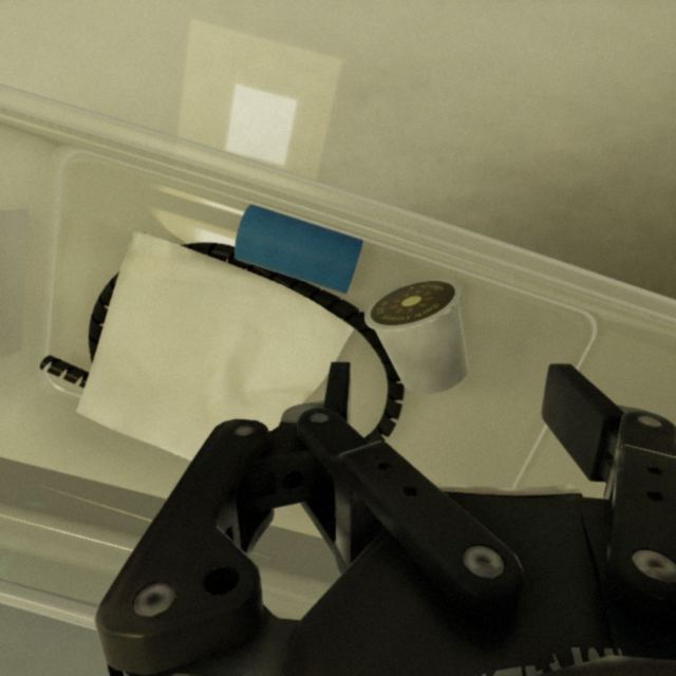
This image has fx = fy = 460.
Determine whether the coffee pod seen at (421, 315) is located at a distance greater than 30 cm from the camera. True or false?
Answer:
False.
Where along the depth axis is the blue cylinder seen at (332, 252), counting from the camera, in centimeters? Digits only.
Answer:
21.9
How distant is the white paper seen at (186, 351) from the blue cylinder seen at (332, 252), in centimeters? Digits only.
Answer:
10.5
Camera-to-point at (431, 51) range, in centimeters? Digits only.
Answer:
21.4
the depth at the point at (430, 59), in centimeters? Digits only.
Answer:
21.5
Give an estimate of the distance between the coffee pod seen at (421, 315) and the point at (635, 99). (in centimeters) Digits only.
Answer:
14.4
